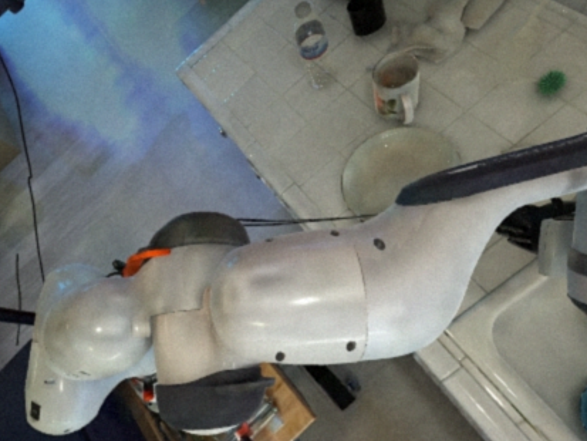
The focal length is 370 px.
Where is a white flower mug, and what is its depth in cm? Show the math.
Pixel: (402, 96)
Endpoints: (373, 87), (418, 87)
Apparent size = 418 - 373 = 45 px
Real size ≈ 8.4 cm
Distance from the camera = focal length * real size / apparent size = 370 * 8.4 / 45 = 69.1 cm
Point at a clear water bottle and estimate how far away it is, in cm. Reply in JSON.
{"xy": [314, 27], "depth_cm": 71.0}
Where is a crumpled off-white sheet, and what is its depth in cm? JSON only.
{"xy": [486, 0], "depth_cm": 74.8}
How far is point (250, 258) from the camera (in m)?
0.276
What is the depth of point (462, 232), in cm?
26.2
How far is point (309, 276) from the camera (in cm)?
25.9
